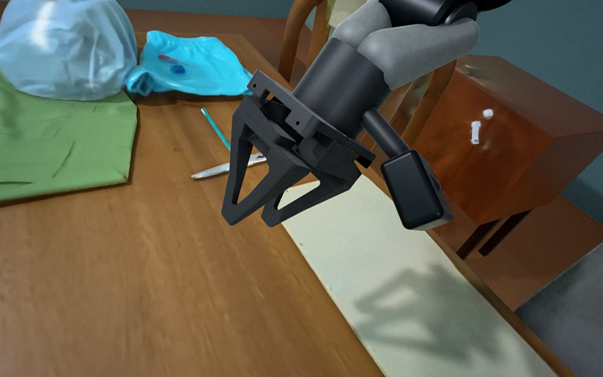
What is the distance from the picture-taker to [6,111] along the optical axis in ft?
1.562

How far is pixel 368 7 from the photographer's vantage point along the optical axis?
22.7 cm

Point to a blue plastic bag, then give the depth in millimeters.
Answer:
(184, 72), 667 millimeters

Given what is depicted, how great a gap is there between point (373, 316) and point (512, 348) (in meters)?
0.163

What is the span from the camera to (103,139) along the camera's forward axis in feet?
1.569

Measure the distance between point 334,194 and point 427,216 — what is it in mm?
102

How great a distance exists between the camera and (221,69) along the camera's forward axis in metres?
0.704

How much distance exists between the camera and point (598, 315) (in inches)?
14.45

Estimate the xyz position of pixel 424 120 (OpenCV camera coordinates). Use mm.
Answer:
(298, -164, 799)

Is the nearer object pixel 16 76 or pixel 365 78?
pixel 365 78

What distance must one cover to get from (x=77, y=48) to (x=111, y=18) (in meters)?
0.078

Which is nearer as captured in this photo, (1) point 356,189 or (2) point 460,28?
(2) point 460,28

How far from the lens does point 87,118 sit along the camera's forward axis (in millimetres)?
504

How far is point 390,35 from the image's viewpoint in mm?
204

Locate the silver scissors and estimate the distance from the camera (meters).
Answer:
[210, 171], 0.477 meters

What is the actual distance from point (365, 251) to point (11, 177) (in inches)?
17.43

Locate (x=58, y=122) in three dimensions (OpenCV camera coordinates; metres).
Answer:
(-0.357, -0.097, 0.484)

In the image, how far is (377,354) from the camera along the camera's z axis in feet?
1.107
